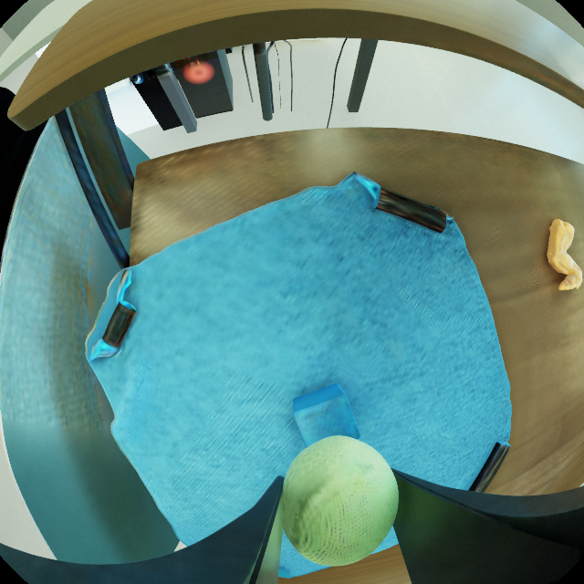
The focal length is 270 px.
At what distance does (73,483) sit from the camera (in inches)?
5.84

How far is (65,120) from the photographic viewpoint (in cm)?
9.5

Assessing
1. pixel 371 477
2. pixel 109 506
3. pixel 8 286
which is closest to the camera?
pixel 371 477

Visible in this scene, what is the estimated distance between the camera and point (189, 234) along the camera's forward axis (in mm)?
175

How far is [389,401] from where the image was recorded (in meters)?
0.158

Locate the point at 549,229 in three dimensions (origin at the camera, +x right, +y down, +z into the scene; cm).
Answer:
(24.5, -5.9, 17.0)

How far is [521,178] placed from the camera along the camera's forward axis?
17.9 centimetres

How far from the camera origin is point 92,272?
10.02 inches

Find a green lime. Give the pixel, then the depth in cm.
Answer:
(363, 503), 6.2 cm

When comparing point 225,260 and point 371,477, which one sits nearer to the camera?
point 371,477

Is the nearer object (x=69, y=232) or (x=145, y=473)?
(x=145, y=473)

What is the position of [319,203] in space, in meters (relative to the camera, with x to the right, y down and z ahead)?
(0.018, -0.058, 0.173)

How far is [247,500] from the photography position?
15.0 centimetres

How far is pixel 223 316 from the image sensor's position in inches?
6.52

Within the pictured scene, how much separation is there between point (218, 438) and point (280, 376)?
6.1 cm

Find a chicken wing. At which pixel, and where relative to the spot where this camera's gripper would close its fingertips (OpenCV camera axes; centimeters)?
(560, 229), offset (23.0, -13.5, 6.4)

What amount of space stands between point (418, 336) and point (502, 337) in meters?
0.080

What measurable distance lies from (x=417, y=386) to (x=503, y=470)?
139mm

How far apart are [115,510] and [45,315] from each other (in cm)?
22.4
